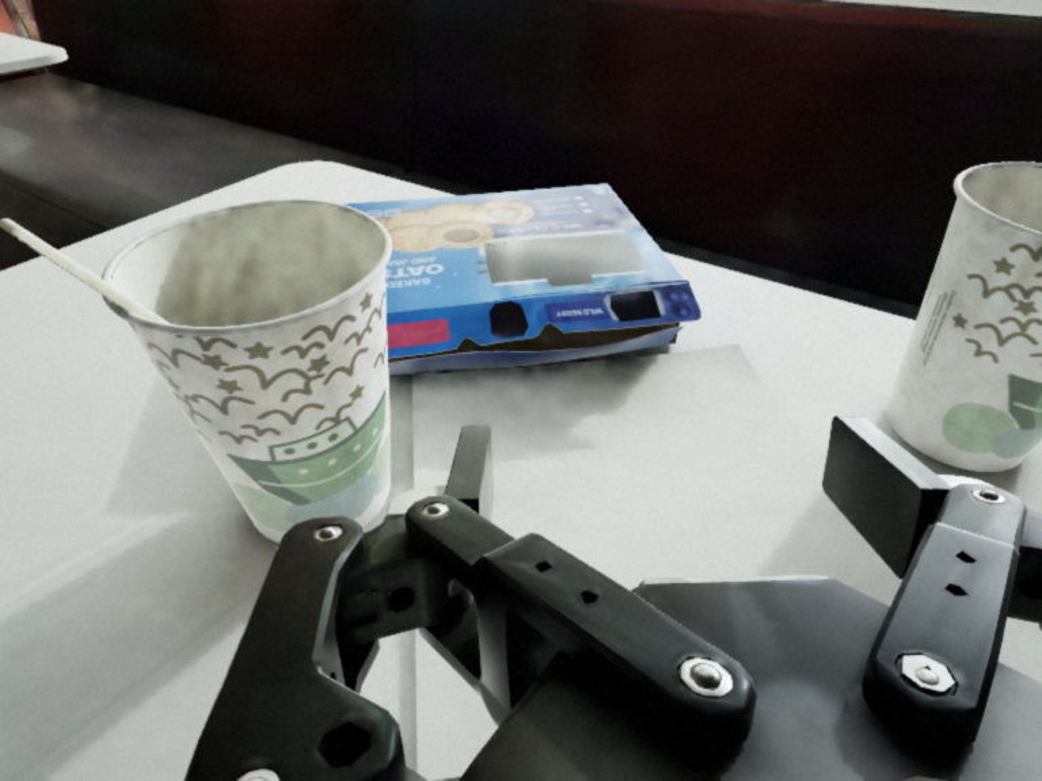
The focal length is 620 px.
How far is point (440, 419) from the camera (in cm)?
30.6
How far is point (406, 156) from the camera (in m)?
1.24
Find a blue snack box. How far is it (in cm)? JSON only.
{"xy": [540, 244], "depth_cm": 36.5}
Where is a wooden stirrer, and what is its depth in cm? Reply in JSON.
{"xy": [133, 304], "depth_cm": 17.4}
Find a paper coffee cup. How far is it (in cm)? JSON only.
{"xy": [258, 377], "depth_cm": 18.3}
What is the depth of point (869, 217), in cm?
85.2
